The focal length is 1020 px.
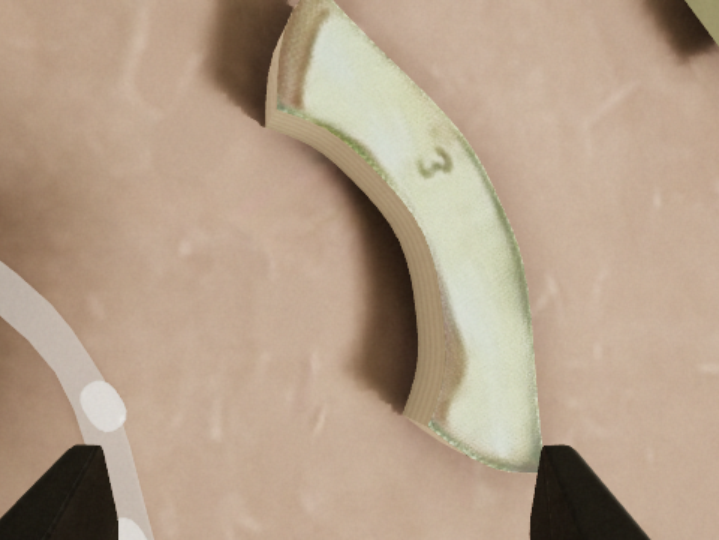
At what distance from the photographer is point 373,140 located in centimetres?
18.2

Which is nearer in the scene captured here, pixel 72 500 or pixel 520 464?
pixel 72 500

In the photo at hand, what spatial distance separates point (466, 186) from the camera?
7.30 inches

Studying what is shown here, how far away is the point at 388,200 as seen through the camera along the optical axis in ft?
0.625

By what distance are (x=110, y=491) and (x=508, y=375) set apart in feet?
0.310

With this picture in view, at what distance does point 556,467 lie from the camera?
9.9cm

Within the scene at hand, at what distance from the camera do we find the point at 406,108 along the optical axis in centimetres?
18.4

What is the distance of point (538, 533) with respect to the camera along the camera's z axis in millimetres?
107

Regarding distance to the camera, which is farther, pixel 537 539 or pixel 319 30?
pixel 319 30

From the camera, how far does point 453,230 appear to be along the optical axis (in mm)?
185

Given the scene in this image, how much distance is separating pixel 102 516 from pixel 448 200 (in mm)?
98

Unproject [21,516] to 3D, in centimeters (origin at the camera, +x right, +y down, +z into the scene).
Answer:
(-3.0, 2.2, 9.0)

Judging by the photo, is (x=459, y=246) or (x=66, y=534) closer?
(x=66, y=534)

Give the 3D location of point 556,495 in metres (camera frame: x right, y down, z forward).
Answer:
(0.019, 0.022, 0.098)

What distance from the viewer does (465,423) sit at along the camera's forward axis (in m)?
0.184

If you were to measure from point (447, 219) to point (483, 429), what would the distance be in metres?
0.039

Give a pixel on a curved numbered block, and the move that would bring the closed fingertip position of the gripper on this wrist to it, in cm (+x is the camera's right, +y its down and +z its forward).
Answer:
(478,377), offset (2.6, -0.4, 7.6)
